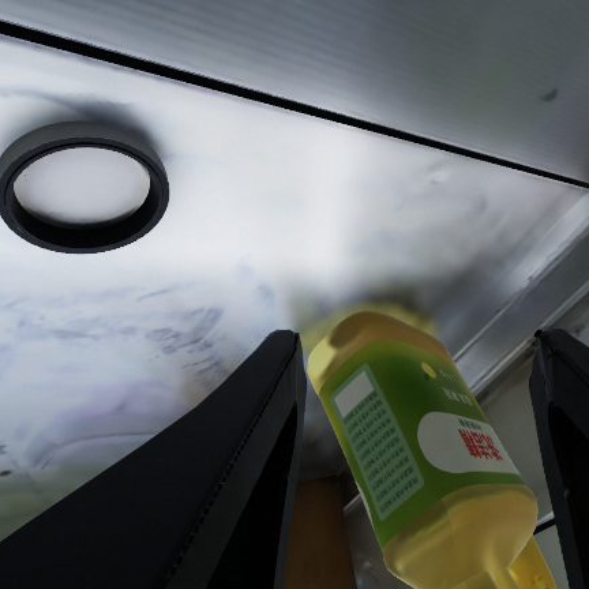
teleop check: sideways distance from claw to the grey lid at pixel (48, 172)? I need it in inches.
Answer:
left by 5.4 inches
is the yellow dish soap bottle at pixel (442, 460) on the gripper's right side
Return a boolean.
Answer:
true
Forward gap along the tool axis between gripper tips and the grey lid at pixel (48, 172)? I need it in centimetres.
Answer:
13.2 centimetres
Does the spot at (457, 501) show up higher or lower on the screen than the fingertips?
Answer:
lower
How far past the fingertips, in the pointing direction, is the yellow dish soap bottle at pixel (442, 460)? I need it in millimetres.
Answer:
148 millimetres
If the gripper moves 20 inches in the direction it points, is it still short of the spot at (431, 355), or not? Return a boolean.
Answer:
false
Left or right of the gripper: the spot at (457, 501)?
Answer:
right
